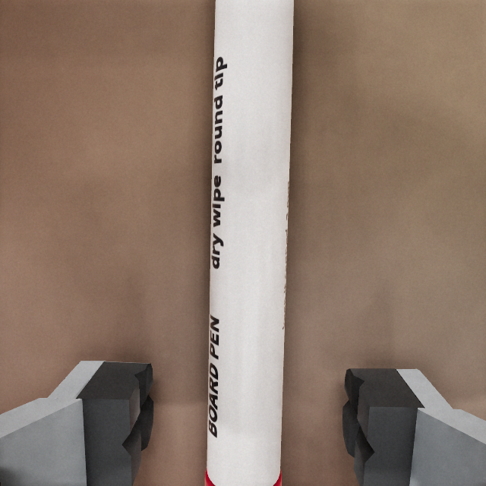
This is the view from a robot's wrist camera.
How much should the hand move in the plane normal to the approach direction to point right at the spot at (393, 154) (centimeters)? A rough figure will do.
3 centimeters to the right, 5 centimeters up
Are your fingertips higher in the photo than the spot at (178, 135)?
no
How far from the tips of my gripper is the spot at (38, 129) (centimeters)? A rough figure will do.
7 centimeters
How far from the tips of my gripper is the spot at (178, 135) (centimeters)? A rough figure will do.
6 centimeters
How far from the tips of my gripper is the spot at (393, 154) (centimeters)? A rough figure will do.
6 centimeters
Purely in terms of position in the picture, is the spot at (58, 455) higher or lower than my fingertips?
lower
